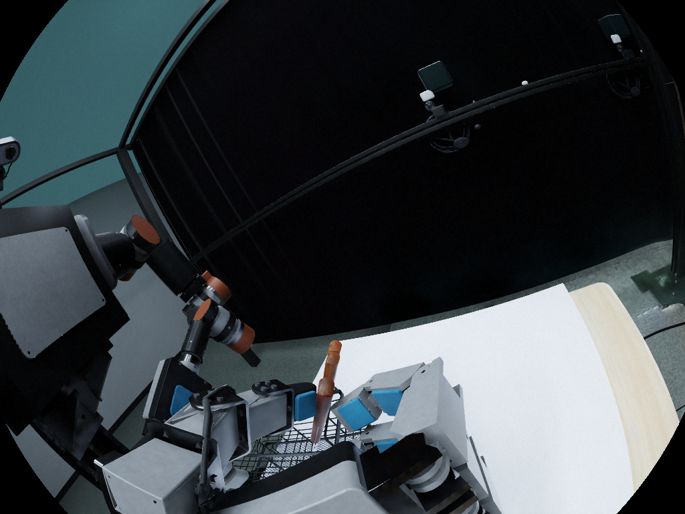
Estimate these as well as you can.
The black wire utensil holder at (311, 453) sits 8 inches from the camera.
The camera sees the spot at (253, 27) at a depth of 34 inches.
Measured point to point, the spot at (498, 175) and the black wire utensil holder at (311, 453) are 43 inches apart.
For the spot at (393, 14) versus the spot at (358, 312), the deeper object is the spot at (358, 312).
